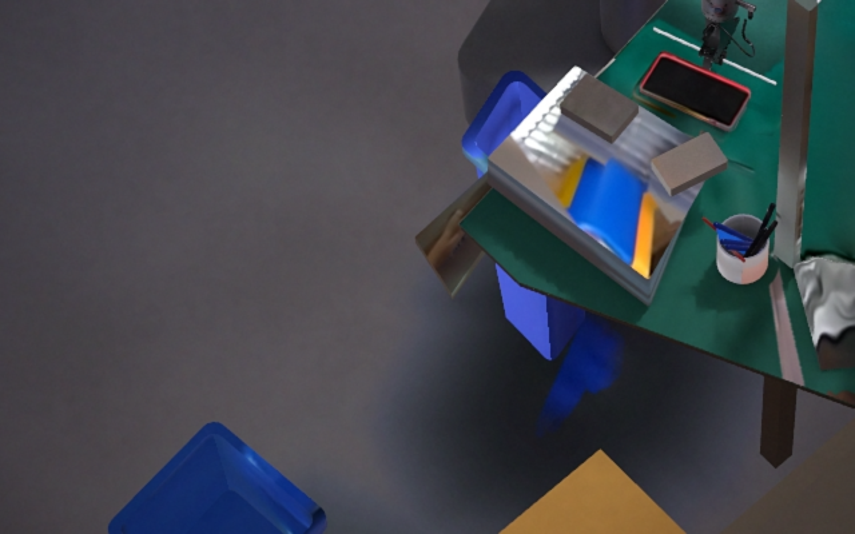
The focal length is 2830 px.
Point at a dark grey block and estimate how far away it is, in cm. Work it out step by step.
Position in the image: (604, 111)
Edges: (570, 91), (627, 125)
Size in the image = √((627 − 570)² + (125 − 91)²) = 66 px
Real size ≈ 10.5 cm
Depth = focal length × real size ÷ size in the image = 2830 × 10.5 ÷ 66 = 450.2 cm
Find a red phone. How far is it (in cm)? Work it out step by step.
Position in the image: (669, 83)
Edges: (649, 69), (742, 112)
Size in the image = √((742 − 649)² + (112 − 69)²) = 102 px
Real size ≈ 16.6 cm
Depth = focal length × real size ÷ size in the image = 2830 × 16.6 ÷ 102 = 460.6 cm
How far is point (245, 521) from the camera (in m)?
4.92
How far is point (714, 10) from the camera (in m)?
4.29
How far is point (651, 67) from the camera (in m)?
4.50
